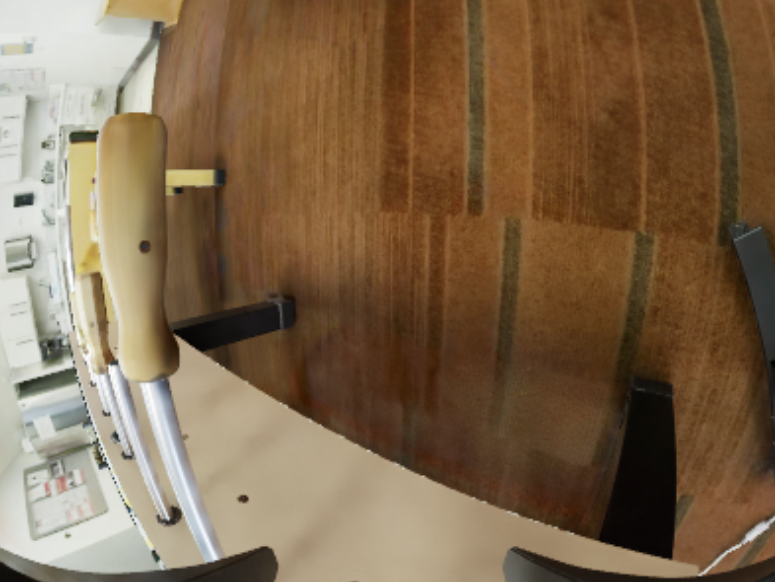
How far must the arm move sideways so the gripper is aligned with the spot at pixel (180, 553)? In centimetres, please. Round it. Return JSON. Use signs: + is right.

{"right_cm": -21}

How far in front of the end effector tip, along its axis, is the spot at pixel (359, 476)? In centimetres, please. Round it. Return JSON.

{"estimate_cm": 26}

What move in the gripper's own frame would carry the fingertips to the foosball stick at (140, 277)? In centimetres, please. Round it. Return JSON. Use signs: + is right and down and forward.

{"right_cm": -11, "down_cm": -8, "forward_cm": 6}

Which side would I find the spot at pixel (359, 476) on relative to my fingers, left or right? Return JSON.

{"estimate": "left"}

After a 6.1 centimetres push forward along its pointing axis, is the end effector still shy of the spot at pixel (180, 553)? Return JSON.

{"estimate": true}

